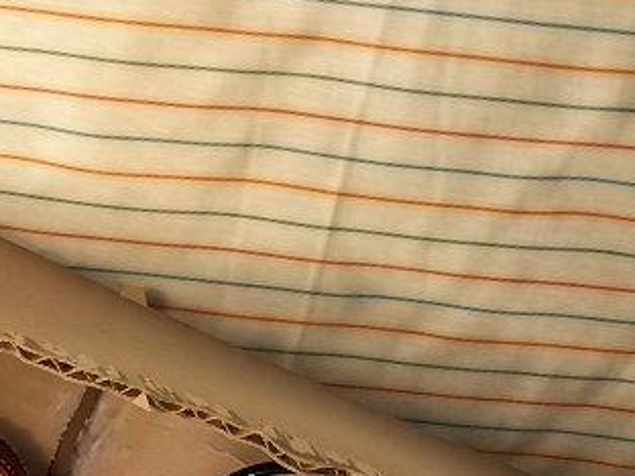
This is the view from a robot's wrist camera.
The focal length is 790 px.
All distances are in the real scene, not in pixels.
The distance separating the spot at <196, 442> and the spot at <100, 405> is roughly 0.029 metres.
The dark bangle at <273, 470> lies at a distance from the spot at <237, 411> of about 0.065 metres.
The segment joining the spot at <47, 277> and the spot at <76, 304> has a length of 0.014 metres.
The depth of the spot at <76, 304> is 0.182 metres.
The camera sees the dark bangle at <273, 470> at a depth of 0.215 metres.
